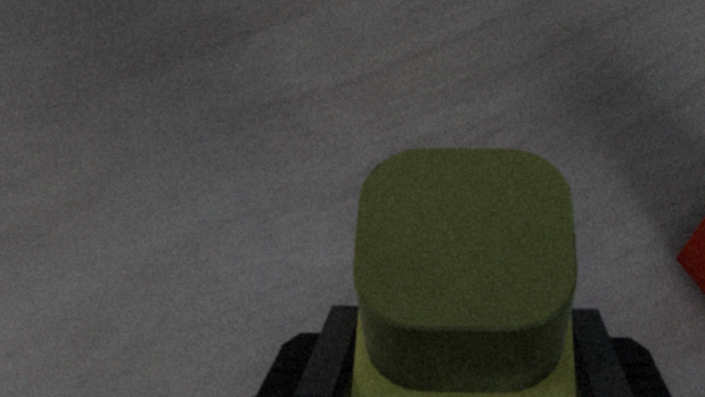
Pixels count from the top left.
What's the distance between the spot at (240, 143) and the yellow-green hollow block located at (481, 273)?
=> 0.140 metres.
The spot at (240, 143) or the yellow-green hollow block located at (481, 273): which one is nearer the camera?
=> The yellow-green hollow block located at (481, 273).
Along the viewing direction, how far away is the spot at (552, 119)?
=> 0.247 metres.
Where along the depth axis is the spot at (17, 152), counting from the camera?
=> 0.243 metres.
How far into the scene is the spot at (35, 163), counting from the camera?
=> 0.241 metres.
Looking at this photo, what's the depth of the spot at (563, 241)?
=> 0.115 metres.
Depth of the spot at (452, 140) from the viewer?
=> 0.244 metres.
From the camera, how far is the spot at (186, 207)?
=> 0.235 metres.
